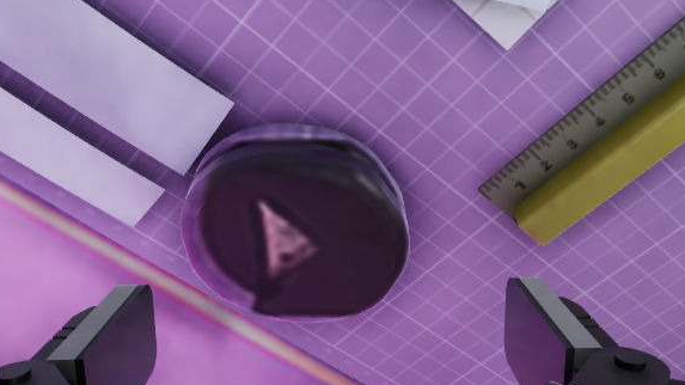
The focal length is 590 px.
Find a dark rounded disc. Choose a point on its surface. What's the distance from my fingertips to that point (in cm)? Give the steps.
Where the fingertips would meet: pixel (331, 307), depth ≈ 14.8 cm
Dark rounded disc: pixel (330, 217), depth ≈ 16.5 cm
Forward = object depth - fingertip depth = 16.5 - 14.8 = 1.7 cm
Right of the fingertips ≈ -0.1 cm
Down from the fingertips ≈ -2.1 cm
Straight-line distance = √(forward² + right² + down²) = √(1.7² + (-0.1)² + (-2.1)²) = 2.7 cm
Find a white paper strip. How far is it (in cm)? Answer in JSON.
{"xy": [46, 40], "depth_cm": 15.3}
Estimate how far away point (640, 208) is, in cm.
19.0
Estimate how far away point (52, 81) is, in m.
0.158
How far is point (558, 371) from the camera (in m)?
0.108
